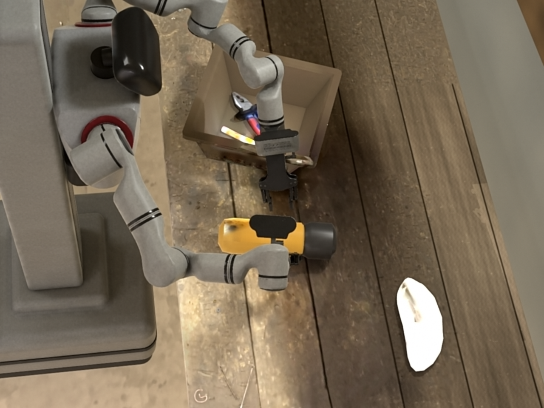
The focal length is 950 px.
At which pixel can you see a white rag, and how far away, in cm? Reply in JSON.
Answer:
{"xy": [427, 335], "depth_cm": 216.1}

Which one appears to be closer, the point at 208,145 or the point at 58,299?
the point at 208,145

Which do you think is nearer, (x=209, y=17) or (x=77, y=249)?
(x=209, y=17)

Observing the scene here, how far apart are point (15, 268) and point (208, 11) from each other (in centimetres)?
107.3

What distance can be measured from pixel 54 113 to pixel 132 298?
925 mm

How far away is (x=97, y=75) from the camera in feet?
6.603

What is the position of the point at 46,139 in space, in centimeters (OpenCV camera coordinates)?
(-49.0, -14.0, 206.8)

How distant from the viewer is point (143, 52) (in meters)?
1.941

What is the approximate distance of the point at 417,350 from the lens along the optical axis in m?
2.146

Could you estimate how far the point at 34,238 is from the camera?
2456mm

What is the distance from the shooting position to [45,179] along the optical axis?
87.09 inches

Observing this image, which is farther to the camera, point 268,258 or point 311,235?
point 311,235

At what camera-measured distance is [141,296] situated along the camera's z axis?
2.798 meters

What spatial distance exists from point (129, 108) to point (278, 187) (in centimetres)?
40.8

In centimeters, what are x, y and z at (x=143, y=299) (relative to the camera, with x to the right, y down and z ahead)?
(-37.7, 28.0, 279.6)

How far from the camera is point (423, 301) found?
220.7 cm

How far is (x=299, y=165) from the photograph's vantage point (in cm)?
227.7

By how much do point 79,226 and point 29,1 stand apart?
1.146m
